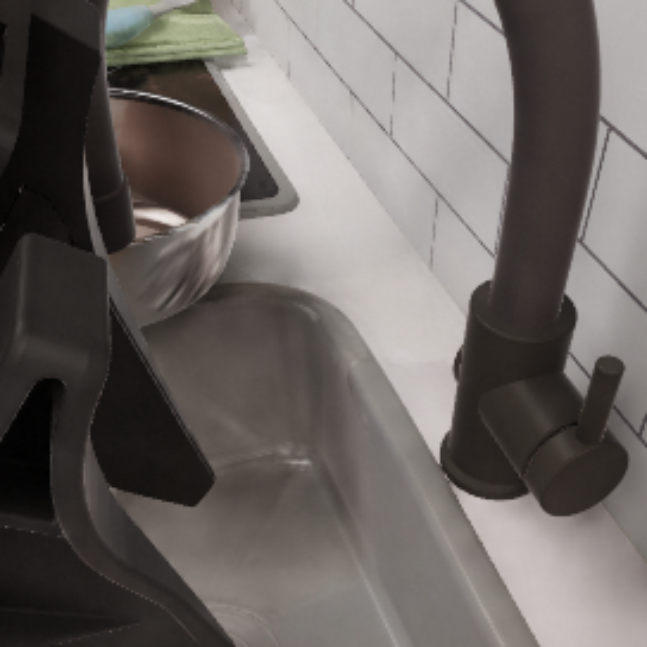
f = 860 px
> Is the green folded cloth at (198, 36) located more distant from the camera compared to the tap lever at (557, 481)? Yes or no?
Yes
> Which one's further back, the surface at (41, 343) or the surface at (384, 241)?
the surface at (384, 241)
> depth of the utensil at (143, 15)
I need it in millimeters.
About 533 millimeters.
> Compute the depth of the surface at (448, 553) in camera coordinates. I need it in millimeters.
I'd estimate 251 millimeters.
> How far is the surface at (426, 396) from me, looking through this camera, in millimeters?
It's 313 millimeters away.
